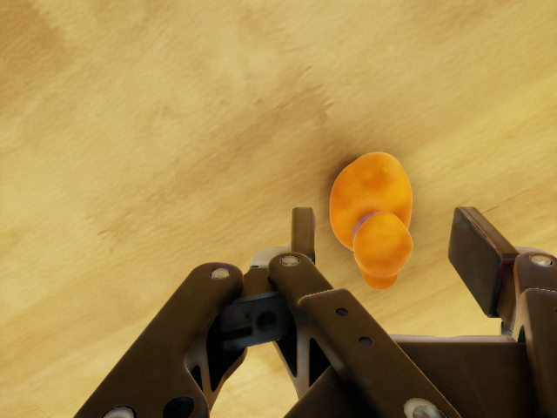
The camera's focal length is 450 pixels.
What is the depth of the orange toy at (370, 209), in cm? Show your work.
Physical size ≈ 5.7 cm
Opposite edges: (370, 152), (372, 288)
Size in pixels = √((372 - 370)² + (288 - 152)²) = 136 px
Depth = focal length × physical size / size in pixels = 450 × 5.7 / 136 = 18.9 cm
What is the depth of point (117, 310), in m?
0.247
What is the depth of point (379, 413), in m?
0.071
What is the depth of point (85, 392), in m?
0.270
